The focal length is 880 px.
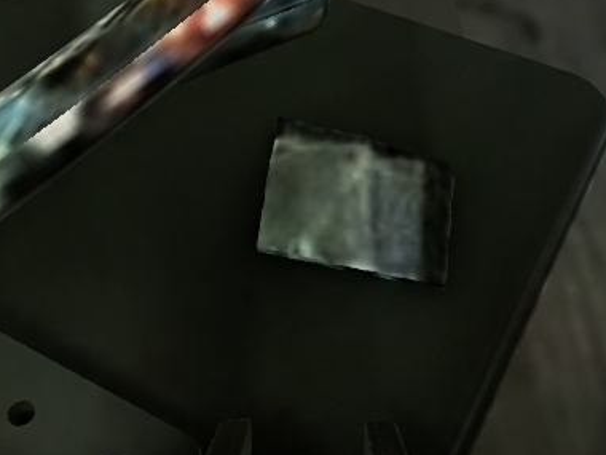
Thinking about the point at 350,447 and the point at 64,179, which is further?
the point at 64,179

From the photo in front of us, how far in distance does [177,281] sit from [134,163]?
0.041 meters

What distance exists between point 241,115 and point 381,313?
7.3 centimetres

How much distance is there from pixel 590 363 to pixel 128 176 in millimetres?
1062

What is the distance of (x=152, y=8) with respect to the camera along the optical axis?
0.094 m

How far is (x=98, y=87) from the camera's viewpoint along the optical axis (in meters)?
0.090

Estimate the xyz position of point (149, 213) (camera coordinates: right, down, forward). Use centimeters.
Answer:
(-3.9, -0.4, 22.8)

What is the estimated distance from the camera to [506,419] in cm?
114.5

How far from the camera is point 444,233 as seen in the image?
0.707ft

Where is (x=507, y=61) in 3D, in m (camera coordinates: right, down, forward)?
(0.059, -0.048, 0.254)

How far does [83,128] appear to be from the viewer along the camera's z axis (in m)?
0.090

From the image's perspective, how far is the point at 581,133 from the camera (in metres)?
0.237

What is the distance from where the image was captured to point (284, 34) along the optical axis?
0.543 ft

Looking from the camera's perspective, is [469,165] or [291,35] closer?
[291,35]

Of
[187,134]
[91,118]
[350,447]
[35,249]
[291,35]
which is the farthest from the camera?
[187,134]

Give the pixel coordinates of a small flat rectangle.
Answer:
[369, 192]

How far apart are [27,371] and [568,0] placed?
1.581 meters

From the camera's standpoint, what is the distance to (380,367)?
0.653 ft
